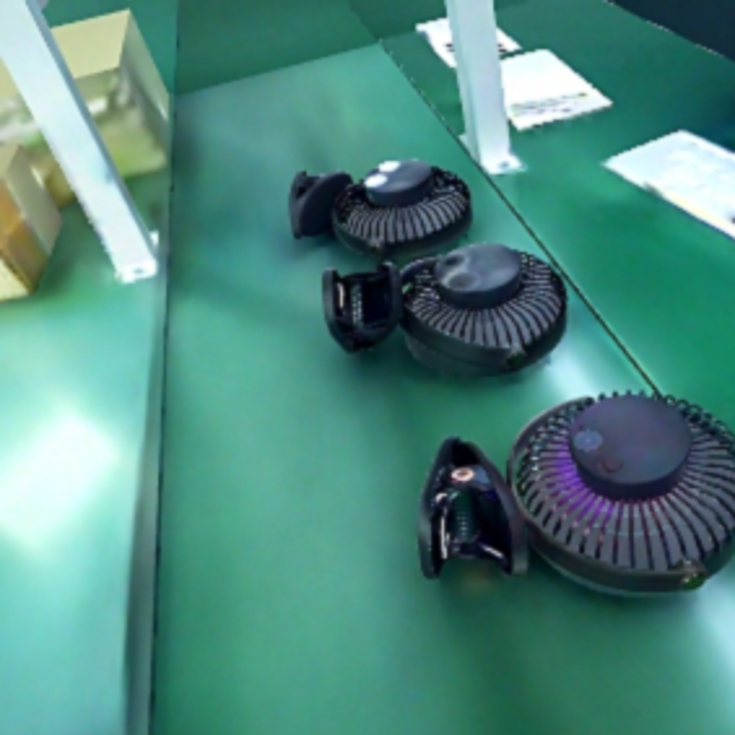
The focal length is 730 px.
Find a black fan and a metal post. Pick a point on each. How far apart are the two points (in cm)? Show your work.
Black fan: at (502, 305), depth ≈ 60.8 cm
Metal post: at (24, 66), depth ≈ 70.9 cm
Offset in the image plane ≈ 51.5 cm
Depth offset = 70.9 − 60.8 = 10.1 cm
Straight-line distance = √(offset in the image plane² + depth offset²) = √(51.5² + 10.1²) = 52.5 cm
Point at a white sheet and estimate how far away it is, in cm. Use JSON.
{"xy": [689, 175], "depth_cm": 80.2}
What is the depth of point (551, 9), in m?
1.36
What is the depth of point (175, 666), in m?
0.46
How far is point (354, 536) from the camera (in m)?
0.51
